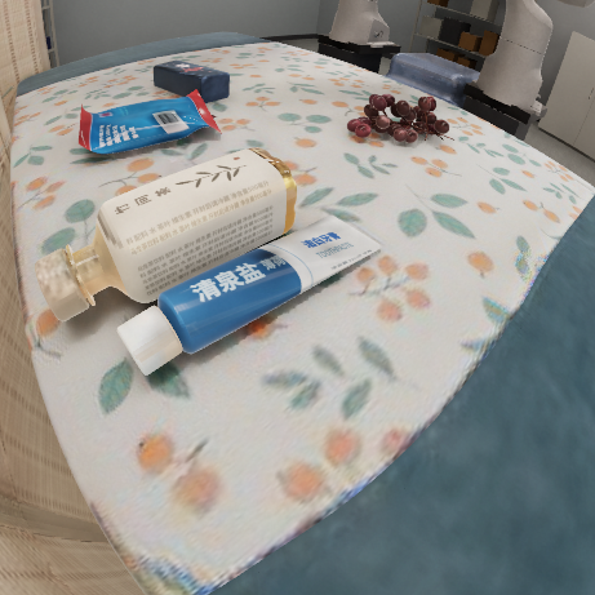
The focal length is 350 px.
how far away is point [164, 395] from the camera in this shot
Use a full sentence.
Seen from the camera, point [164, 395] lies at a depth of 18.0 centimeters.
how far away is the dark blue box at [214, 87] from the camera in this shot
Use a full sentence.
The distance between the camera and the dark blue box at [214, 87] comes out to 43.2 centimeters.
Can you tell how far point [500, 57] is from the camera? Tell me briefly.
Point [500, 57] has a depth from the camera of 52.9 centimeters.
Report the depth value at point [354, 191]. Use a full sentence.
In this image, the depth of point [354, 191] is roughly 32.0 centimeters.
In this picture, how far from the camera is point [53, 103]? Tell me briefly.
Point [53, 103] has a depth from the camera of 45.7 centimeters.
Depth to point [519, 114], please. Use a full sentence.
In this image, the depth of point [519, 114] is roughly 56.4 centimeters.
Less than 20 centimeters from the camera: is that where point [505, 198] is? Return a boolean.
False
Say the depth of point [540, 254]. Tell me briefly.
The image puts point [540, 254] at a depth of 27.5 centimeters.
